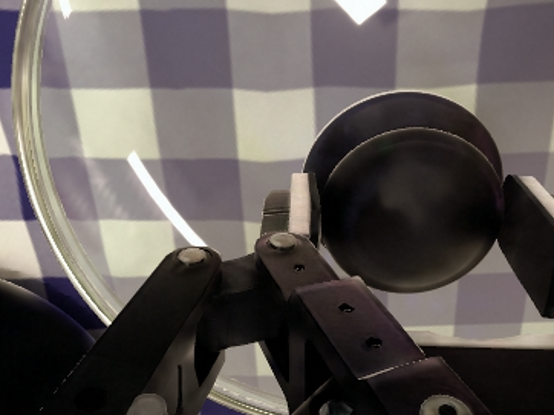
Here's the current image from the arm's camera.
Taking 3 in as the threshold, is the surface at (518, 209) beyond it from the camera? -> Yes.
The surface at (161, 377) or the surface at (204, 389): which one is farther away from the camera? Tell me briefly. -> The surface at (204, 389), by depth.
Is the surface at (377, 97) at a shallower depth than the surface at (377, 316)? -> No.
Find the distance between the surface at (518, 209) and the surface at (204, 389). Tell me briefly. -> 3.5 in
Can you tell how far the surface at (436, 143) is from the camera? Tell me briefly. -> Maybe 5.7 in.
Range to the surface at (443, 205)? Tell me briefly. -> The depth is 5.6 in.
Not the pixel distance, the real one: how far is the surface at (377, 97) from the surface at (161, 377)? Tell me briefly. -> 3.9 in
